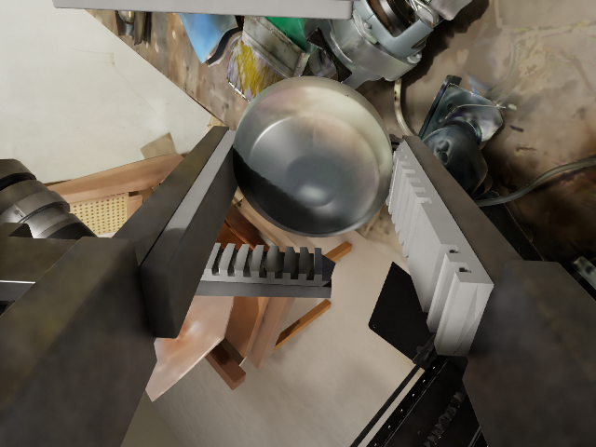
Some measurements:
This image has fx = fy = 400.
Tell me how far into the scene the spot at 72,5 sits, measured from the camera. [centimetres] I'd estimate 7.1 cm.
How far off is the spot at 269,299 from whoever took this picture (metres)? It's roughly 1.108 m from the lens.
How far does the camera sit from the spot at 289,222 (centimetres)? I'd estimate 8.5 cm.
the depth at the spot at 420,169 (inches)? It's roughly 3.0 in from the lens.
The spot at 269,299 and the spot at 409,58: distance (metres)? 0.905 m or so.
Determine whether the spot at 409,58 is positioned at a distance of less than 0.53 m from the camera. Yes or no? yes
